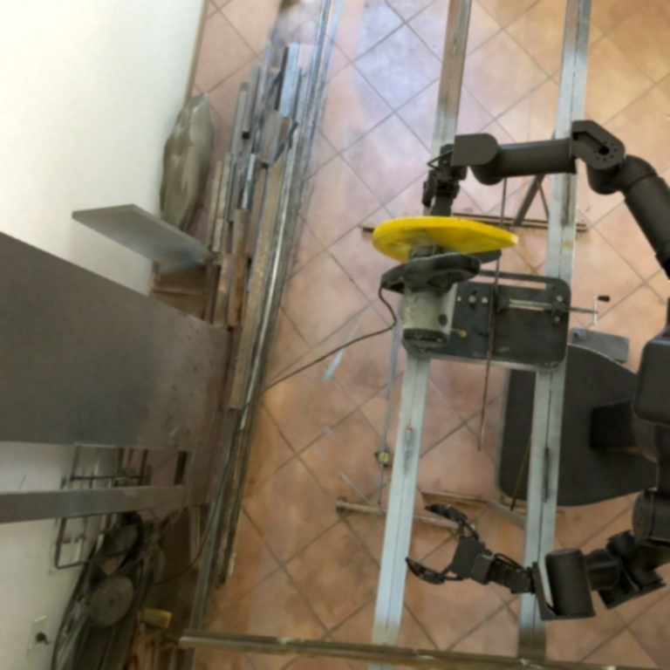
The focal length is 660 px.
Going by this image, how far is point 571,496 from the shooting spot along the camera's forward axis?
2.282m

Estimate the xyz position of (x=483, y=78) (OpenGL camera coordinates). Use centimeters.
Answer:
(64.6, 111.5, -285.8)

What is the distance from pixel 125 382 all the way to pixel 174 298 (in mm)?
792

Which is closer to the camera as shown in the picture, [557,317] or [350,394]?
[557,317]

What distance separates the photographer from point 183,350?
241.3 cm

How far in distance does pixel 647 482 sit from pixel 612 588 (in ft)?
3.251

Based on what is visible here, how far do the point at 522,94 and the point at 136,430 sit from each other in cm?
209.1

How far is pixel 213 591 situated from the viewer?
260.0cm

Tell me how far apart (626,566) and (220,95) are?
2494 millimetres

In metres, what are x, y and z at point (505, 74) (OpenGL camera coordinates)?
(0.738, 1.128, -2.850)

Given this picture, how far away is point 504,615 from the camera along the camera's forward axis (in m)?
2.477

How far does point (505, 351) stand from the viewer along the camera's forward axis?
65.23 inches

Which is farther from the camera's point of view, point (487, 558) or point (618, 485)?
point (618, 485)

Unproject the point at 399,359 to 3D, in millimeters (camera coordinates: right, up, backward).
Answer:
(261, -101, -2683)

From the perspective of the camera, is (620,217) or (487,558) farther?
(620,217)

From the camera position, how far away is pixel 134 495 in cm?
218.8

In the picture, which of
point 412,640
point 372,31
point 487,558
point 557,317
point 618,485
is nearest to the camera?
point 487,558

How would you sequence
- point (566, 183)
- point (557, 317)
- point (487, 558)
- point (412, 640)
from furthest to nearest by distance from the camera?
1. point (412, 640)
2. point (566, 183)
3. point (557, 317)
4. point (487, 558)

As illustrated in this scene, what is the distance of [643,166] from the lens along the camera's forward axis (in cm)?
133.1

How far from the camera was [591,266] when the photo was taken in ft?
8.761

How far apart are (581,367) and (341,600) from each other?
1.264 metres

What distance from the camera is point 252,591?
8.480 ft

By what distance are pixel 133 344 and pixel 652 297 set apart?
1.989m
